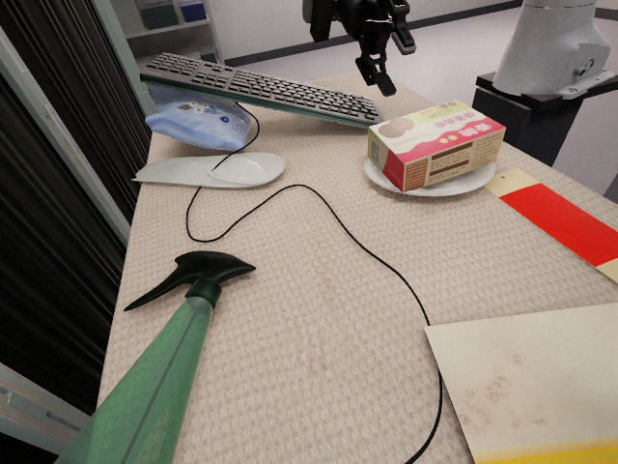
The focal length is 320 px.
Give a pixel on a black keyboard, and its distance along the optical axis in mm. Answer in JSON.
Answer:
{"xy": [271, 90], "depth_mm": 593}

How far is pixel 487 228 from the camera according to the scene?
39.3cm

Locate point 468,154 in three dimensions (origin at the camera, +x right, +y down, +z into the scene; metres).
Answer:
(0.216, -0.105, 0.434)

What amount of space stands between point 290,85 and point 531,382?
59.7 centimetres

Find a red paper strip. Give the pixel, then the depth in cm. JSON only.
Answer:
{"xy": [602, 251], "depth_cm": 34.5}

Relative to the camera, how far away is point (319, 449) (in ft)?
0.801

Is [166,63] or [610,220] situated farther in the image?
[166,63]

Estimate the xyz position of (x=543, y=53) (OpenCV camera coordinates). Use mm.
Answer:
(420, -319, 577)

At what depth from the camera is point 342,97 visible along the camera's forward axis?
25.29 inches

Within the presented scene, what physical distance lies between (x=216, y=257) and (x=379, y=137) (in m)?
0.272

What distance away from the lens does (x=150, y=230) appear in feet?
1.505

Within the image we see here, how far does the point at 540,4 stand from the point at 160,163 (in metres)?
0.712

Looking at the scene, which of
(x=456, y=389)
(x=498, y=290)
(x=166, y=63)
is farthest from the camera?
(x=166, y=63)

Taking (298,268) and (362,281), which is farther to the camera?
(298,268)

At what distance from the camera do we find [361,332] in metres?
0.310

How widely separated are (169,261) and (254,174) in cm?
19.2

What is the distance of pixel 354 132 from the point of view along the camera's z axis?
2.000 ft

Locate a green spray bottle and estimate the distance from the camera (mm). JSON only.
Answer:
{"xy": [158, 394], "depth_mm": 234}

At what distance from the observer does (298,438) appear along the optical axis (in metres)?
0.251

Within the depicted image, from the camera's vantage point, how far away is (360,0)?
0.486 metres
